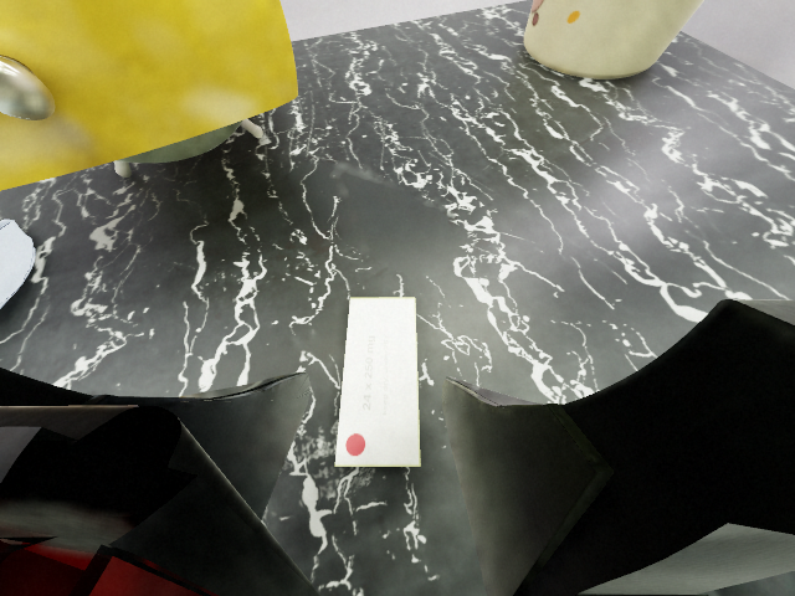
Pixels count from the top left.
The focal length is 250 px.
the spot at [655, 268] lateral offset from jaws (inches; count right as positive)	+9.2
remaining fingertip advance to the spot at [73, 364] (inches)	1.8
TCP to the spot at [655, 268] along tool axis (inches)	4.3
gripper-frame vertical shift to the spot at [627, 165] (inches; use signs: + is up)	+3.0
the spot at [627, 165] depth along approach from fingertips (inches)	8.6
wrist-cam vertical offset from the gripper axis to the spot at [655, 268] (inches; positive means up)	+0.2
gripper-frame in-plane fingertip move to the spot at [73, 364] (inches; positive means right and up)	[-9.1, -1.7]
